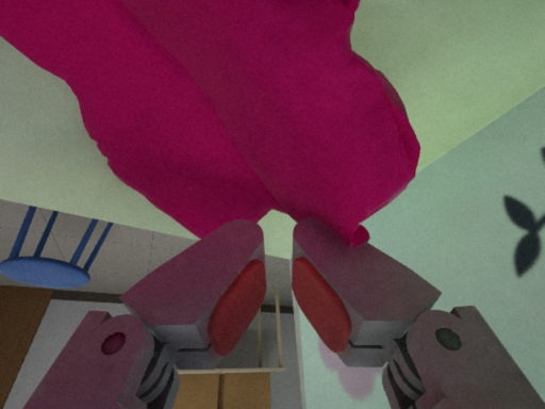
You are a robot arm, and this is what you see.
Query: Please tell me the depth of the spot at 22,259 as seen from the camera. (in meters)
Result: 0.992 m.
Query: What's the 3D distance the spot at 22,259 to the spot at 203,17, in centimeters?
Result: 134.1 cm.
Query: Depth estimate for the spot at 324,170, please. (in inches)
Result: 3.1 in.
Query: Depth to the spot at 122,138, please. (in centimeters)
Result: 17.1 cm.
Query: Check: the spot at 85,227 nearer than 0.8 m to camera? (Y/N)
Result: N.
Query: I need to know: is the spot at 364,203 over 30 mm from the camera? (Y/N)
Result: Y.
